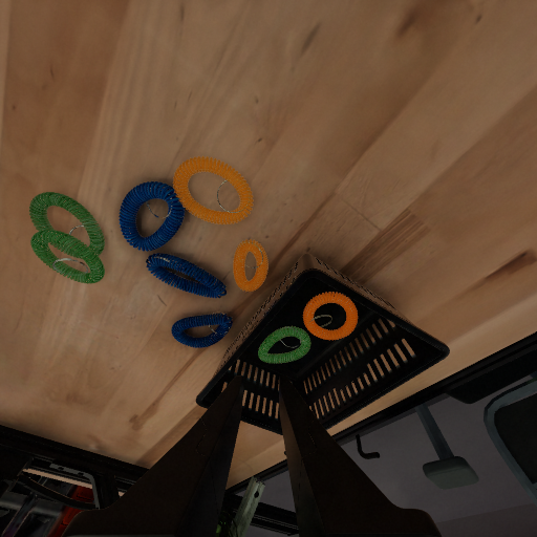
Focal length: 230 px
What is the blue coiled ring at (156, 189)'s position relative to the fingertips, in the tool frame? 6.7 cm left, then 9.8 cm up, then 5.8 cm forward
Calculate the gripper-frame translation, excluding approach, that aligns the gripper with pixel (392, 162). 8.0 cm right, then 11.4 cm up
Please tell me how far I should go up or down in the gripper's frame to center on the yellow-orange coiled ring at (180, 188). 9.9 cm up
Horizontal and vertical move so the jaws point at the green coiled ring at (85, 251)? 12.6 cm left, then 5.6 cm up
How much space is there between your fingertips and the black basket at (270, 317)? 3.4 cm
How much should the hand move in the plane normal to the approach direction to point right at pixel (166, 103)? 5.4 cm left, then 14.4 cm up
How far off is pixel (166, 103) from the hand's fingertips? 16.5 cm
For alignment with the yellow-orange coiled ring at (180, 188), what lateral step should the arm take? 5.1 cm left
